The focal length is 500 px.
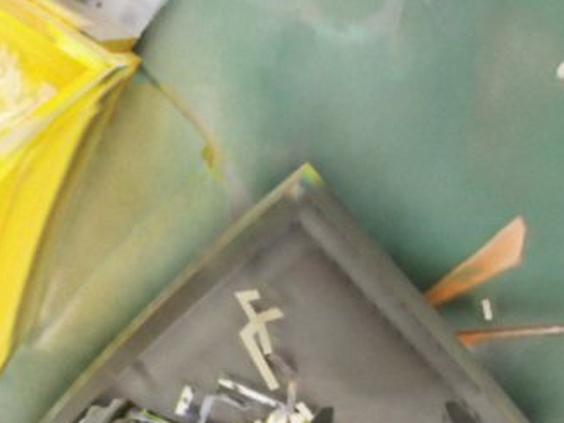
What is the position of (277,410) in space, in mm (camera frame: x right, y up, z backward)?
(-3, -72, -174)

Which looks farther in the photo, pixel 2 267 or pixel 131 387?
pixel 131 387

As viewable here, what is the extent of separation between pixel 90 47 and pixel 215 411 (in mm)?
135

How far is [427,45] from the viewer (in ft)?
0.461

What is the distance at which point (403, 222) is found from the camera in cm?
16.0

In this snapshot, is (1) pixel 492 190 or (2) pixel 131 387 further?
(2) pixel 131 387

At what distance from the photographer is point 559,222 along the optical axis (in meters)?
0.150

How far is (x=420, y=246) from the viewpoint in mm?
162

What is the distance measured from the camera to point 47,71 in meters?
0.150

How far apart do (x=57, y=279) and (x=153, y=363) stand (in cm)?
5.3

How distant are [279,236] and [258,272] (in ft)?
0.047

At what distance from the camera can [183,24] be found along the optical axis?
150mm

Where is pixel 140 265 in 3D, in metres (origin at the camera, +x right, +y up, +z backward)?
(-0.053, -0.018, -0.181)

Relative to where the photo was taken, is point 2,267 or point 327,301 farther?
point 327,301

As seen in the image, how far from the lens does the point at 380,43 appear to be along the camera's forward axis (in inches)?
5.63

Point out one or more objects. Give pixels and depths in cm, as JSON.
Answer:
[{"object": "beige bent strip", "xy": [248, 298], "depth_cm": 14.8}]

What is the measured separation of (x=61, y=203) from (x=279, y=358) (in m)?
0.091

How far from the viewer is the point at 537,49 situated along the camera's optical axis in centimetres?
13.4
